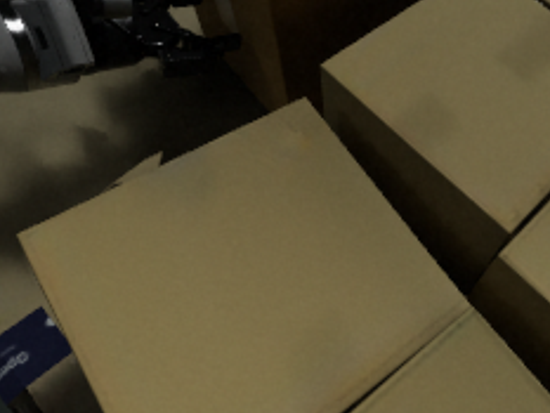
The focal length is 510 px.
[INFO] the spot at pixel column 317, row 71 vs the spot at pixel column 329, row 74 depth delta: 0.15 meters
[INFO] the spot at pixel column 444, row 362 observed depth: 0.37 meters
[INFO] point-to-point distance the spot at pixel column 10, row 326–the spot at pixel column 317, row 71: 0.46 meters
[INFO] depth reading for the spot at pixel column 383, row 326: 0.40 meters
[INFO] the spot at pixel column 131, row 62 distance from viewpoint: 0.63 meters
[INFO] farther object (the spot at pixel column 404, row 400 | the spot at pixel column 10, row 326): the spot at pixel column 10, row 326
